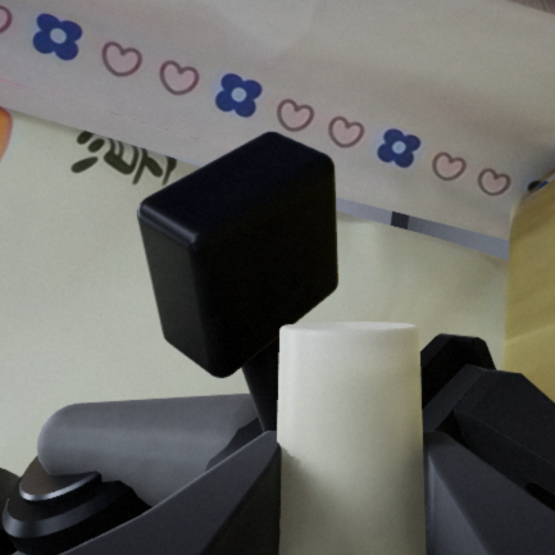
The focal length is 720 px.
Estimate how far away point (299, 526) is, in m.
0.073
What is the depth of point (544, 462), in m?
0.157
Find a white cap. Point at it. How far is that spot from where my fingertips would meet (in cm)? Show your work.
Where the fingertips would meet: pixel (355, 478), depth ≈ 8.8 cm
White cap: pixel (362, 369), depth ≈ 7.4 cm
Forward = object depth - fingertip depth = 7.4 - 8.8 = -1.4 cm
Right of the fingertips ≈ 0.1 cm
Down from the fingertips ≈ -1.7 cm
Distance = sqrt(forward^2 + right^2 + down^2) = sqrt((-1.4)^2 + 0.1^2 + (-1.7)^2) = 2.2 cm
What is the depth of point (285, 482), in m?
0.075
